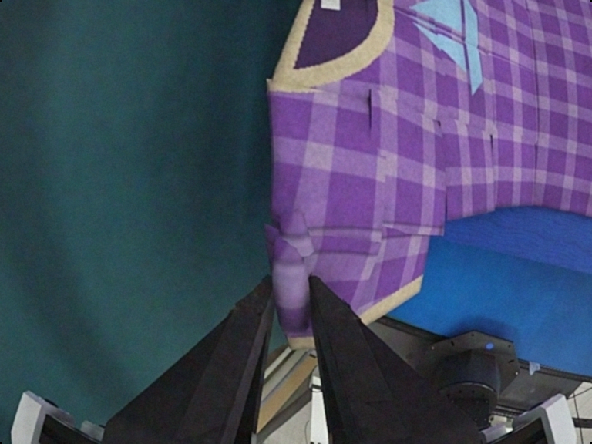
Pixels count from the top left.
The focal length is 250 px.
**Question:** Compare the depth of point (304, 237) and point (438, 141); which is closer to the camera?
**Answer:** point (304, 237)

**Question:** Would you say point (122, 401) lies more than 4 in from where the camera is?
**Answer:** yep

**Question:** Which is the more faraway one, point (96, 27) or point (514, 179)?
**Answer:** point (514, 179)

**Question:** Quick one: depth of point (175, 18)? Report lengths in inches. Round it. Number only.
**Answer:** 6

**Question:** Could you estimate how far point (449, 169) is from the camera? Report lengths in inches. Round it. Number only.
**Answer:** 6

